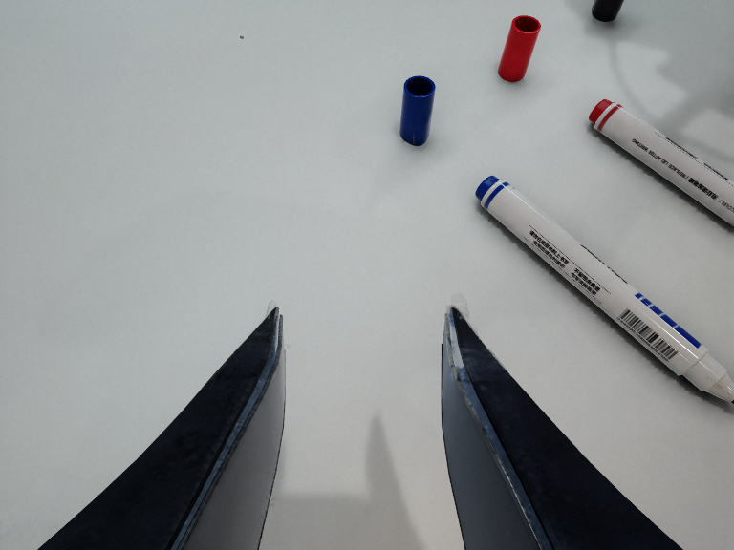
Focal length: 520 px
1. what sideways move puts the gripper in line with the marker at (572, 260)?
right 0.086 m
2. How far is it from the fingertips to the point at (683, 361)?
roughly 0.152 m
3. So is the point at (639, 325) left of the fingers, or right of them?
right
4. In the approach direction, what's the distance between the fingertips and the point at (639, 325)?
roughly 0.071 m
5. State whether the point at (672, 362) appears left or right of the gripper.
right
6. Would a 0.09 m advance of the TCP along its approach vector fall short of the point at (672, 362)?
no
7. Checking: how far is the marker at (572, 260) from my camera right now?
roughly 0.217 m
